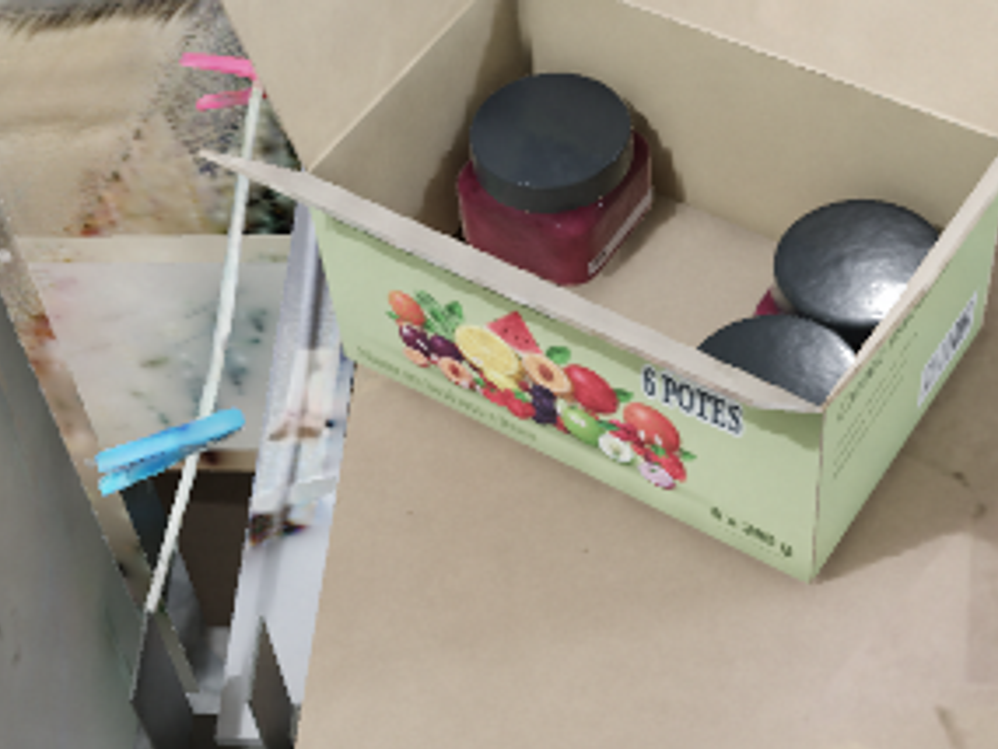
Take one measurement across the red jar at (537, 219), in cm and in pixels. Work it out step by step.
True size ≈ 10.4 cm
Edge pixels: (462, 233), (651, 200)
Size in pixels = sqrt((651 - 462)^2 + (233 - 200)^2) = 192 px
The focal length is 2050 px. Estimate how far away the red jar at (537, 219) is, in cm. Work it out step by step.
Distance = focal length * true size / size in pixels = 2050 * 10.4 / 192 = 111.0 cm
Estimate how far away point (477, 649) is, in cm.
99.7
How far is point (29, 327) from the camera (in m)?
1.66
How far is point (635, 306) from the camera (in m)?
1.09
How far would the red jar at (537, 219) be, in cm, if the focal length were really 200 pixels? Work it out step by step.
Distance = focal length * true size / size in pixels = 200 * 10.4 / 192 = 10.8 cm
